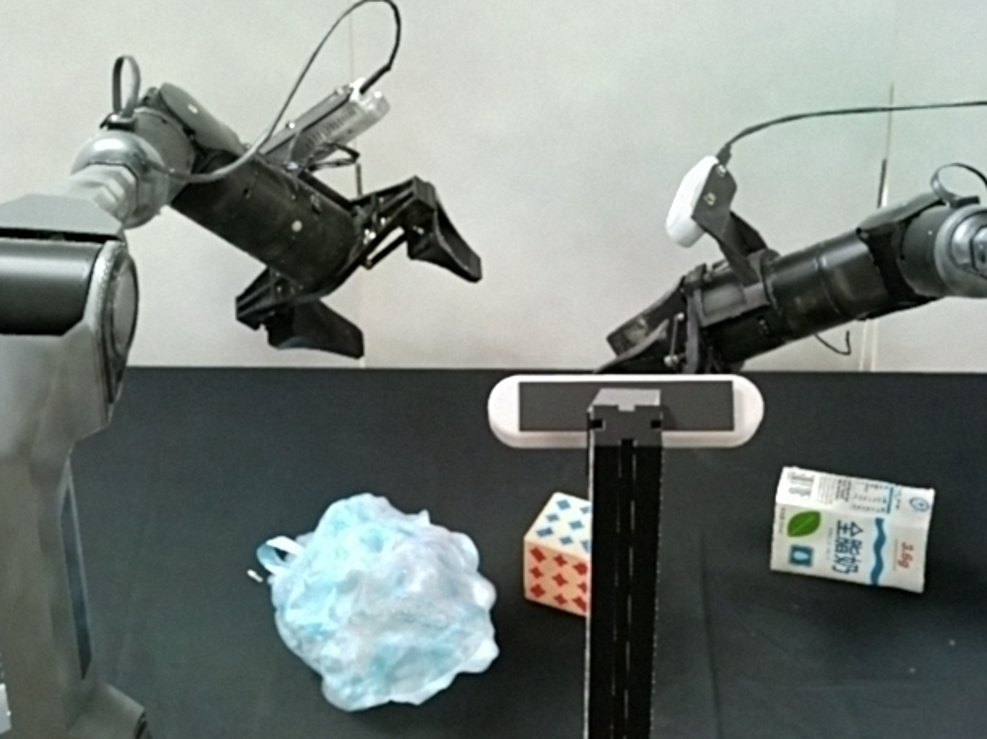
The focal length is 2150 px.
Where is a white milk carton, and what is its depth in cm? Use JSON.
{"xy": [811, 533], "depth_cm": 152.8}
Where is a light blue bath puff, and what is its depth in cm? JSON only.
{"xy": [376, 637], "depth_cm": 141.8}
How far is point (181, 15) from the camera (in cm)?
162.3
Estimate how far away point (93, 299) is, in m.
1.029
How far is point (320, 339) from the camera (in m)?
1.423
